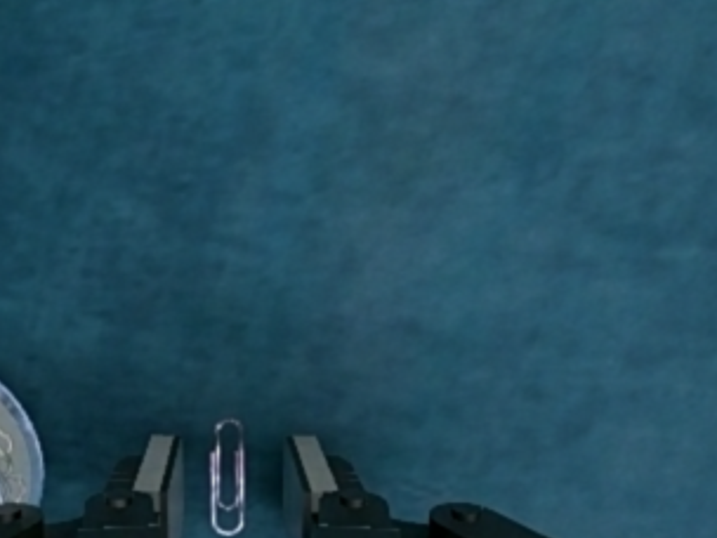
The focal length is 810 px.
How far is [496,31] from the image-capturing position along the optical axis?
0.180 meters

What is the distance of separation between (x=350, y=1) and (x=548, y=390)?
9.5cm

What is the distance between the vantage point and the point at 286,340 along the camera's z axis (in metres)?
0.180

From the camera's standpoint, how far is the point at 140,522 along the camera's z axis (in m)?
0.125

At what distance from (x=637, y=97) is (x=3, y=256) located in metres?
0.139

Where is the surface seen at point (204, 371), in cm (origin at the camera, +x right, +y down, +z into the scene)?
(-3.5, 2.3, 17.8)

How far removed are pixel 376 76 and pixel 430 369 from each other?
0.212 feet

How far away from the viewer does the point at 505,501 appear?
193 mm

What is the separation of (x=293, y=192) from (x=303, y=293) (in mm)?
22

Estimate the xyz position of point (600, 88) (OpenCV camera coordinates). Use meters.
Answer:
(0.049, -0.037, 0.185)

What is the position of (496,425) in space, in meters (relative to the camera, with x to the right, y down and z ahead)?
(0.031, 0.037, 0.190)

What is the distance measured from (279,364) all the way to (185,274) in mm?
29

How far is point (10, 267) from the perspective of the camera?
16.8cm

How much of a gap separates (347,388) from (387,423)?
0.50 inches

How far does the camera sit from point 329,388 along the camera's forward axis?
0.183m

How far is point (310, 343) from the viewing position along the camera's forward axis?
0.594 feet

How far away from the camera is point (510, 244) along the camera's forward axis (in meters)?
0.186

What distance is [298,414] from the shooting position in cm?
18.2
